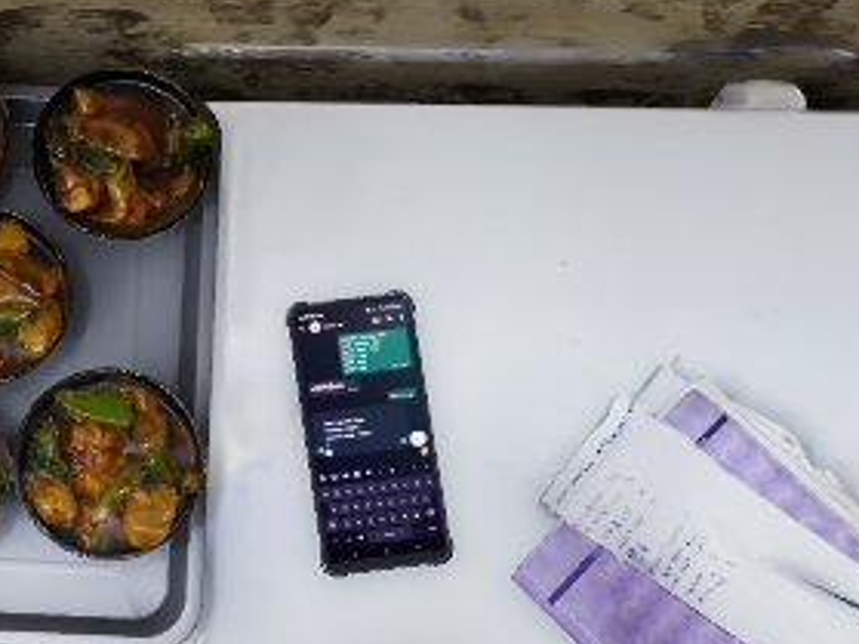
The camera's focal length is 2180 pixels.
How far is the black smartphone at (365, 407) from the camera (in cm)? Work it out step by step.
Actual size ≈ 16.0 cm
Endpoints: (350, 299), (388, 569)
Size in pixels = √((388 - 350)² + (569 - 299)²) = 273 px
Depth = focal length × actual size / size in pixels = 2180 × 16.0 / 273 = 127.8 cm
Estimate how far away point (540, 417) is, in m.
1.294
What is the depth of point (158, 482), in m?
1.232
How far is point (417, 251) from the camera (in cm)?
132.3
